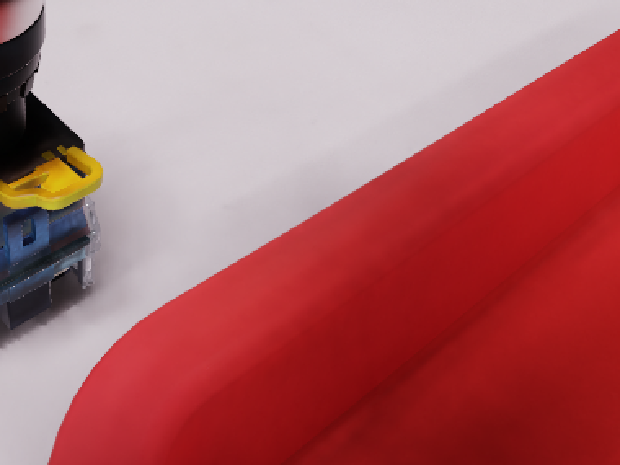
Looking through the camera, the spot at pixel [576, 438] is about 15cm away.
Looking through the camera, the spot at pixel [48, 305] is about 14cm away.
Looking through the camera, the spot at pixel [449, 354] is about 15cm away.
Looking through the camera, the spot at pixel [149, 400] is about 10cm away.
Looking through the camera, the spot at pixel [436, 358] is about 15cm away.
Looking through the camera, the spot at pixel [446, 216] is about 14cm away.
